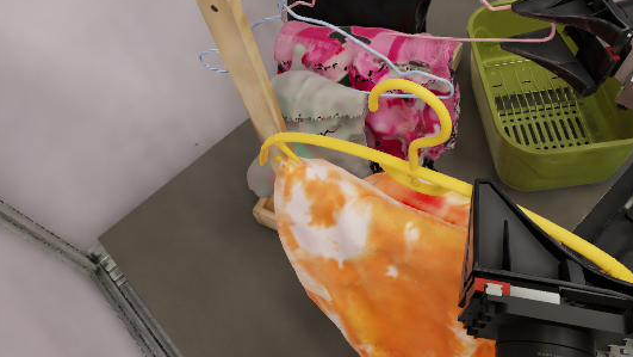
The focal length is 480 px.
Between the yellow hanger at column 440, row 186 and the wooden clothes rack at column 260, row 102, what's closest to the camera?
yellow hanger
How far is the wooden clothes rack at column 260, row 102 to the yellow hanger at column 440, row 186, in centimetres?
32.0
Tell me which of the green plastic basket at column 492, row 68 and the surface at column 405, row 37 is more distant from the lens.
green plastic basket at column 492, row 68
